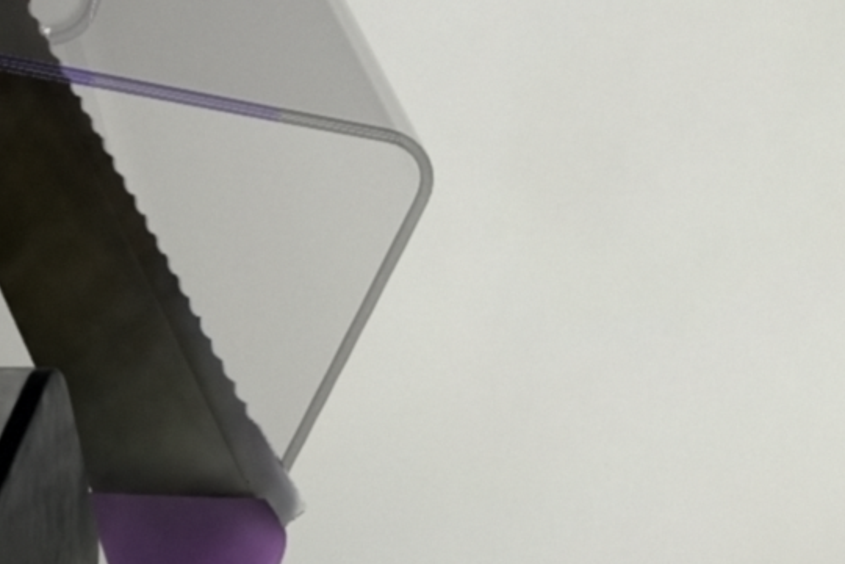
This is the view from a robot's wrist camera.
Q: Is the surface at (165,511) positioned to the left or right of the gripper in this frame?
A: left
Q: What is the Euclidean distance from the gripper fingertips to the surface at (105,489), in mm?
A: 203
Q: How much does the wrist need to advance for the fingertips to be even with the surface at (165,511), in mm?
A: 122
